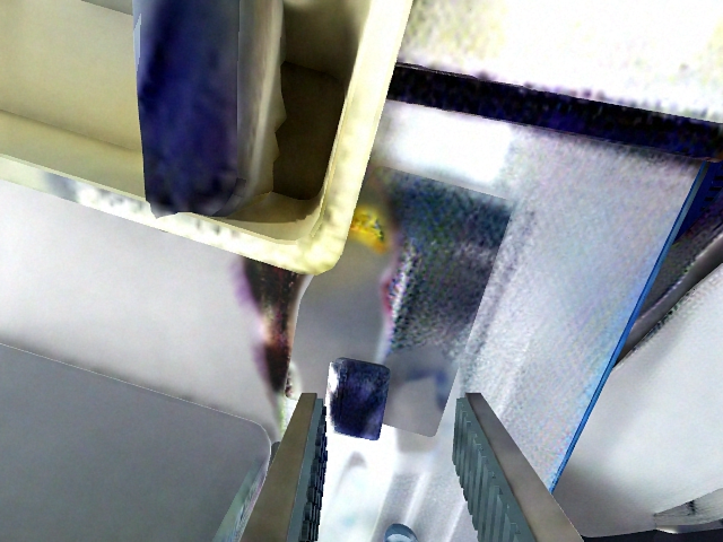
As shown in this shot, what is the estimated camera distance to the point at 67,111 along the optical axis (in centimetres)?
15.7

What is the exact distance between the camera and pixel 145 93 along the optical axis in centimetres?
7.9

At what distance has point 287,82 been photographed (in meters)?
0.146

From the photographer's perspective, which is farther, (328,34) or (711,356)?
(711,356)

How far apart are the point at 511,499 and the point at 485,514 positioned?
14 mm

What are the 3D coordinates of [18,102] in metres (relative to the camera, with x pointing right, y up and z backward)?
(-0.149, 0.073, -0.158)

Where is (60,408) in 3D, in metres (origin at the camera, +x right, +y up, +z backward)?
(-0.121, -0.055, -0.146)

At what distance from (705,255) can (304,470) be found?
340 mm

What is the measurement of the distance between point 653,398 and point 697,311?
3.09 inches

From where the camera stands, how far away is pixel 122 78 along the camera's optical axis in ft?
0.496

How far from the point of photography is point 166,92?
0.078 meters

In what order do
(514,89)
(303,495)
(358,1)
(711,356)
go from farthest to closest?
(711,356)
(514,89)
(358,1)
(303,495)

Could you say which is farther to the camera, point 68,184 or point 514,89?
point 514,89

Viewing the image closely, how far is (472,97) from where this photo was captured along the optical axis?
0.469 feet

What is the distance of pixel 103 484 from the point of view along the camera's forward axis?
120 mm

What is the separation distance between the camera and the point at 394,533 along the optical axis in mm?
183

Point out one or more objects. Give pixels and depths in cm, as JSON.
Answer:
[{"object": "dark rectangular block", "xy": [366, 399], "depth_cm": 16.8}]

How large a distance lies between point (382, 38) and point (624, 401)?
354 millimetres
